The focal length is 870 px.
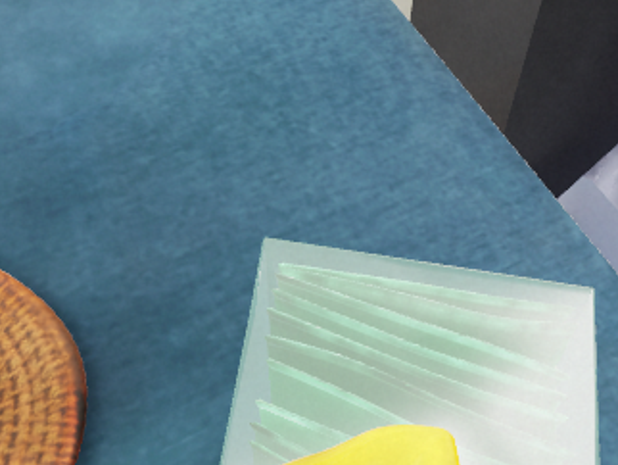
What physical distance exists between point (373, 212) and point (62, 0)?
0.632ft

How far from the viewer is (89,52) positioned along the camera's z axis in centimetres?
42.2

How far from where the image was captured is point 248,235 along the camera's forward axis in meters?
0.362

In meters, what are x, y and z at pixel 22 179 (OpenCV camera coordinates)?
(-0.120, -0.021, 0.378)

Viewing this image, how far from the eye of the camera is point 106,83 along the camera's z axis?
411 millimetres

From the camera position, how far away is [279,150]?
388 mm

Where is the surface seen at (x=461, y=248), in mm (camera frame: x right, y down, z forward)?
(64, 7, 359)

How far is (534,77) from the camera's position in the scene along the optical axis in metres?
0.579

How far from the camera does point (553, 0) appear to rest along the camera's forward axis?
1.726 ft

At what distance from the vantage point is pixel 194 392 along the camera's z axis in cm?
32.1

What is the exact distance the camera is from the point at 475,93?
2.087ft

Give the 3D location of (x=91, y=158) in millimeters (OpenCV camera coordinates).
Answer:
(-93, -31, 385)

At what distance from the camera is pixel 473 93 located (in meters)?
0.639
